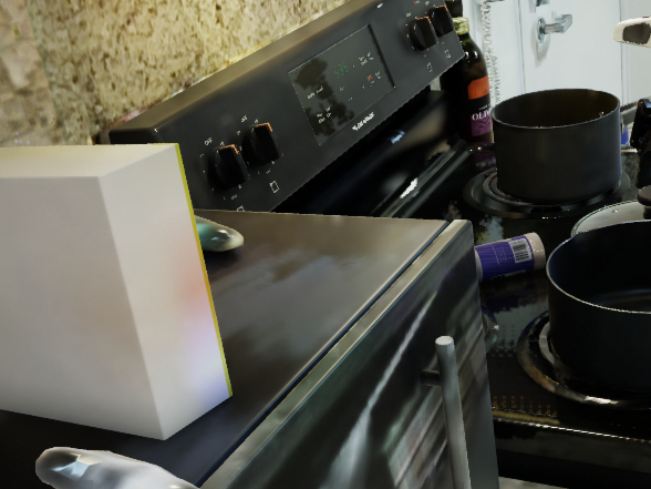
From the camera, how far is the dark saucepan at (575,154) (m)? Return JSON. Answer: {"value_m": 1.382}
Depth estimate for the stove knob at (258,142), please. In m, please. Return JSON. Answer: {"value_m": 1.141}
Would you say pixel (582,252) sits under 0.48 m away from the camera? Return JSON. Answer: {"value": false}
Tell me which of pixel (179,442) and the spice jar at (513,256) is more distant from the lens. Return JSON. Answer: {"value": "spice jar at (513,256)"}
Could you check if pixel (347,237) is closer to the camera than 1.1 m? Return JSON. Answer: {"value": true}
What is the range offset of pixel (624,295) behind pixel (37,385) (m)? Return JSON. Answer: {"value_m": 0.487}
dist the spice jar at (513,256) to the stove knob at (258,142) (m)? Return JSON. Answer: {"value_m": 0.337}
